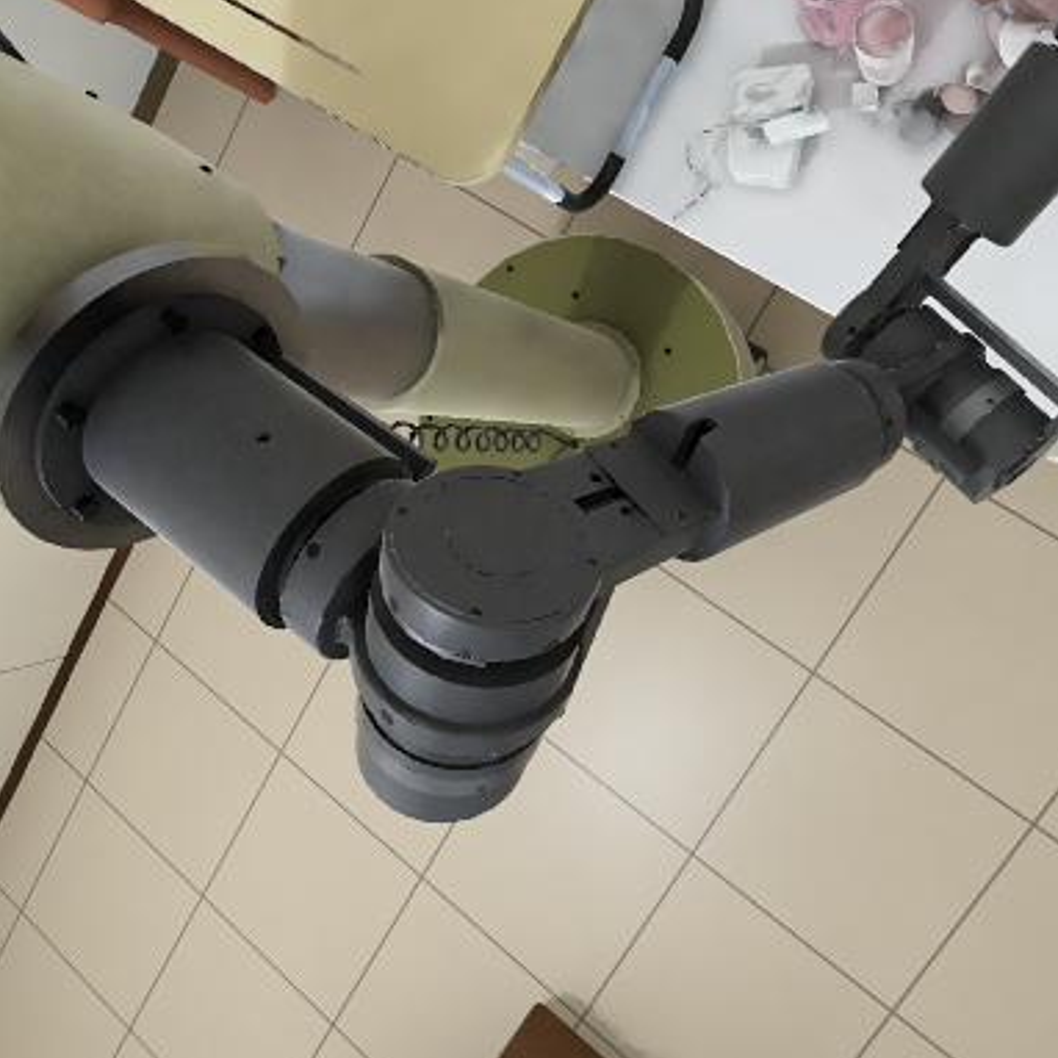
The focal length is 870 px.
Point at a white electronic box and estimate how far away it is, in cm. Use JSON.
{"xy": [760, 90], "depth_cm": 87.6}
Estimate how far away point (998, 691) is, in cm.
155.5
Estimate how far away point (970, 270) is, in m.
0.84
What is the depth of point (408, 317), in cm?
80.3
